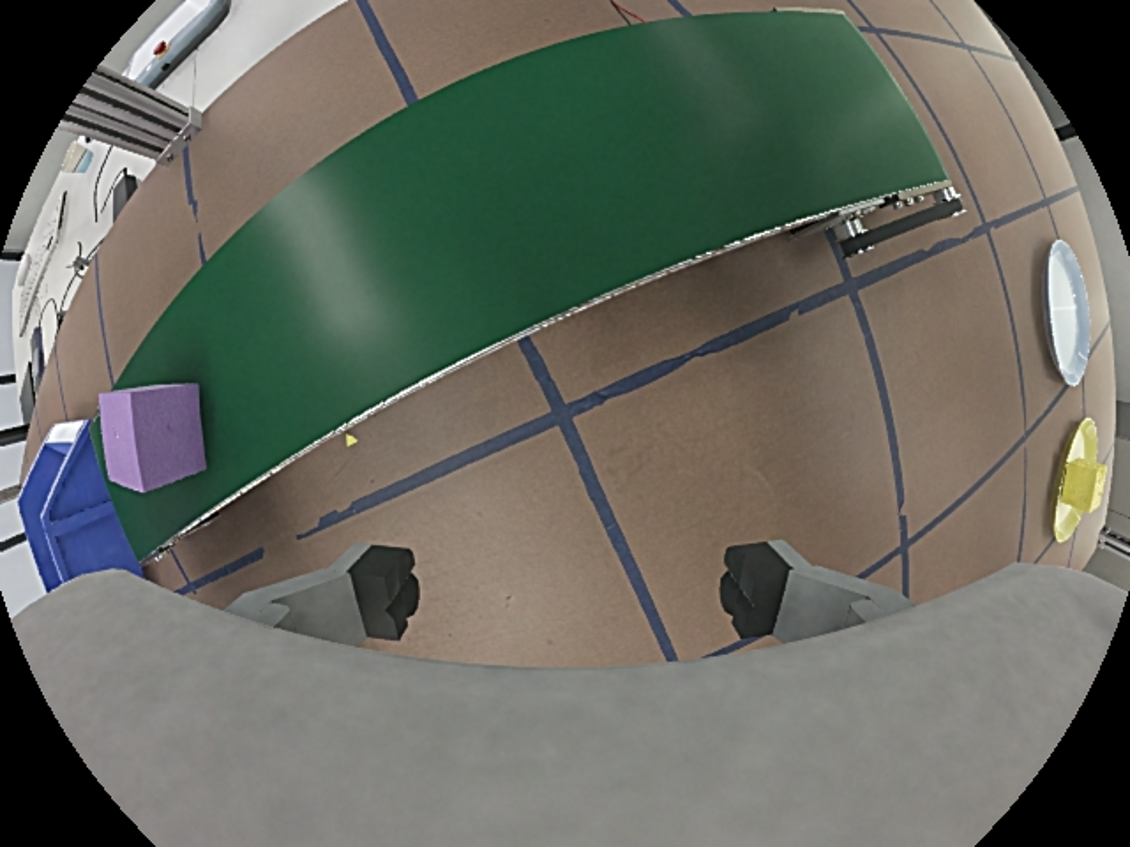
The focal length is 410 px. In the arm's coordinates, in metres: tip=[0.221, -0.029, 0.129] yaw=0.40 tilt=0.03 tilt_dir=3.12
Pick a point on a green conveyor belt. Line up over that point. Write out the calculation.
Green conveyor belt: at (553, 207)
Where the gripper would land: (575, 438)
Offset right in the image ≈ -0.009 m
Offset up in the image ≈ 0.125 m
Image right, in the arm's axes = (cos(yaw), sin(yaw)) = (cos(0.40), sin(0.40)) = (0.921, 0.389)
Image up, in the arm's axes = (-sin(yaw), cos(yaw)) = (-0.389, 0.921)
Move = offset right · image right + offset up · image up = -0.009 · (0.921, 0.389) + 0.125 · (-0.389, 0.921) = (-0.057, 0.112) m
New position = tip + move = (0.221, -0.029) + (-0.057, 0.112) = (0.164, 0.083) m
Length of the move = √((-0.057)² + 0.112²) = 0.126 m
Lined up to begin with (within 0.02 m)? 0.126 ≥ 0.02, so no
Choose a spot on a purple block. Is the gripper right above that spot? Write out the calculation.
Purple block: at (149, 431)
Where the gripper would land: (575, 438)
Offset right in the image ≈ -0.251 m
Offset up in the image ≈ 0.023 m
Image right, in the arm's axes = (cos(yaw), sin(yaw)) = (cos(0.40), sin(0.40)) = (0.921, 0.389)
Image up, in the arm's axes = (-sin(yaw), cos(yaw)) = (-0.389, 0.921)
Move = offset right · image right + offset up · image up = -0.251 · (0.921, 0.389) + 0.023 · (-0.389, 0.921) = (-0.240, -0.076) m
New position = tip + move = (0.221, -0.029) + (-0.240, -0.076) = (-0.019, -0.105) m
Length of the move = √((-0.240)² + (-0.076)²) = 0.252 m
Lined up (within 0.02 m)? 0.252 ≥ 0.02, so no
